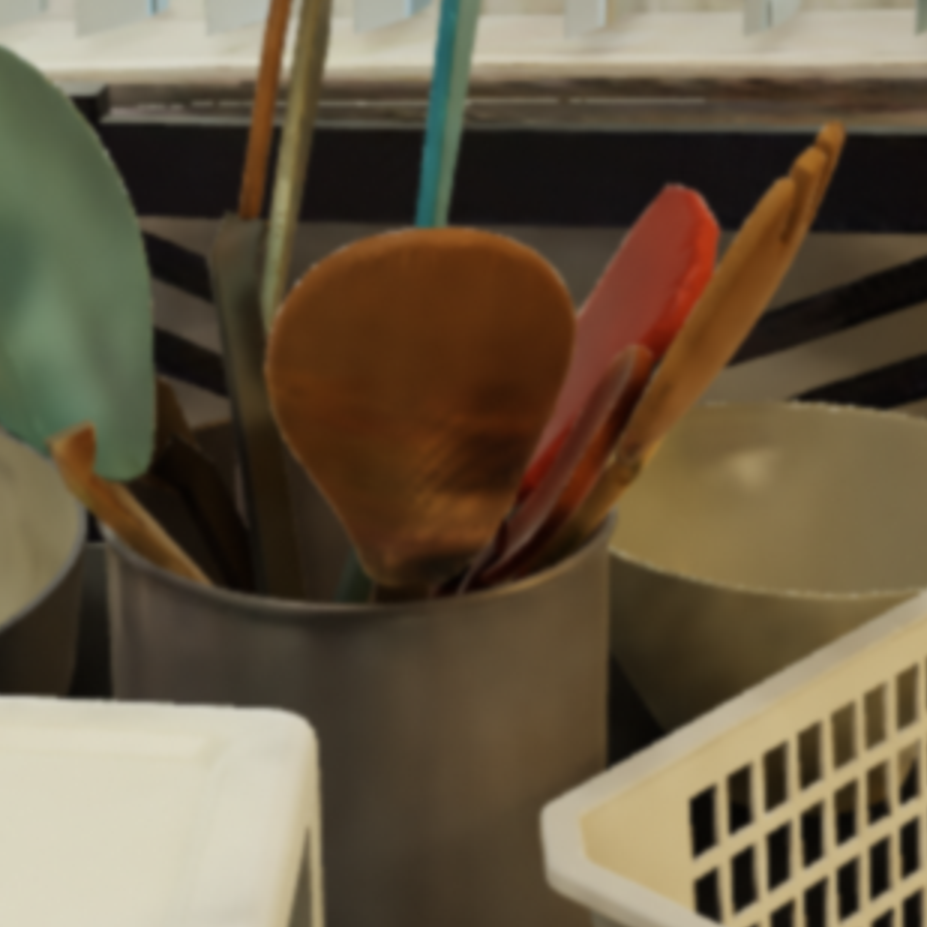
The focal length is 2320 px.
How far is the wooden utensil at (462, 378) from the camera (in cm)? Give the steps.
Real size ≈ 6.5 cm
Endpoints: (306, 467), (575, 314)
Apparent size = √((575 - 306)² + (467 - 314)²) = 309 px
Depth = focal length × real size / apparent size = 2320 × 6.5 / 309 = 48.8 cm
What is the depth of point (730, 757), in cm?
55.0
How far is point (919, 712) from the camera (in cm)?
60.4
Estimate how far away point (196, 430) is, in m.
0.627
